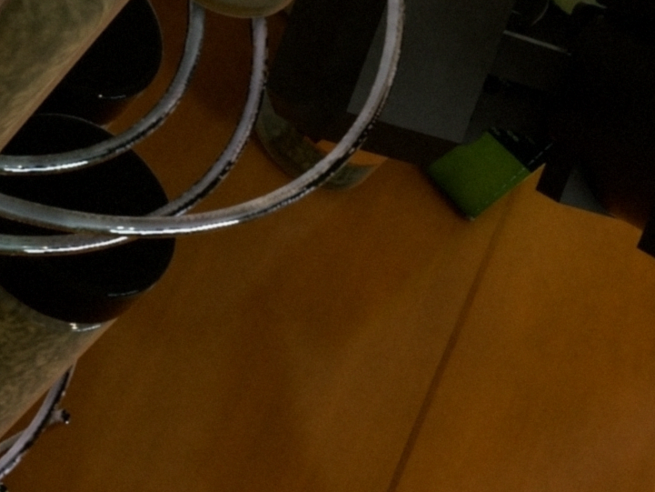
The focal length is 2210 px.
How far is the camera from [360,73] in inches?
19.40

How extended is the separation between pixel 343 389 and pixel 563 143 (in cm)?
12.4

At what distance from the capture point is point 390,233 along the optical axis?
670 mm

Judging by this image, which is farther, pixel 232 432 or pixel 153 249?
pixel 232 432

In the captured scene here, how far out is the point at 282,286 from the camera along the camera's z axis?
630 mm

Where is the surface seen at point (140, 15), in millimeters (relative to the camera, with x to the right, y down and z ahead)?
(-42, -52, 497)

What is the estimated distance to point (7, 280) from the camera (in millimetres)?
446

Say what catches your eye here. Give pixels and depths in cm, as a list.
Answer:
- wire spice rack [168, 215]: 40.9 cm

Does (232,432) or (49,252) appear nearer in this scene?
(49,252)

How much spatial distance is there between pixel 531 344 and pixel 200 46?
0.875 ft

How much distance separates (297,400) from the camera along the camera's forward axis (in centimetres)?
61.0

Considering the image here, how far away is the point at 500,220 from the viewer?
2.311ft

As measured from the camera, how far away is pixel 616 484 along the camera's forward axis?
0.669 meters

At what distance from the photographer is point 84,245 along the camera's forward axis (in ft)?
1.290

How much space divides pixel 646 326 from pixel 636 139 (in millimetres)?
223

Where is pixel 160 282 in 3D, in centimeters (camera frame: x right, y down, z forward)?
(-4.6, 1.0, 60.4)

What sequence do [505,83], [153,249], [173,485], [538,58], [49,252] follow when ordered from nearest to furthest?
[49,252]
[153,249]
[538,58]
[173,485]
[505,83]

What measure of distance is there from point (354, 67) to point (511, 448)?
7.56 inches
